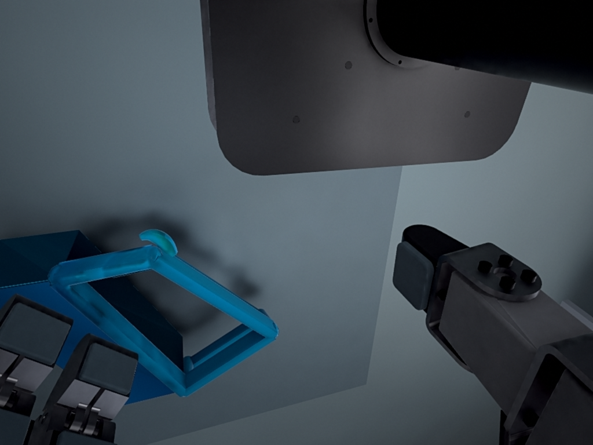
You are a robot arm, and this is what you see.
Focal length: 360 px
A string stretched from point 271,50 to point 581,336 would measure 57.1 centimeters.
When point 395,36 and point 581,336 are compared by distance to the camera, the closer is point 581,336.
The distance between the lens and point 261,74 is 57.4 centimeters.
The range from the camera to point 476,300 is 10.6 centimeters.
The distance from the camera to point 493,44 is 37.7 centimeters.
The camera sees point 271,50 at a depth of 56.1 centimeters.
Point 395,36 lies at a distance from point 261,74 of about 21.3 centimeters.
The segment joining point 230,161 and point 493,44 has a length of 41.7 centimeters.
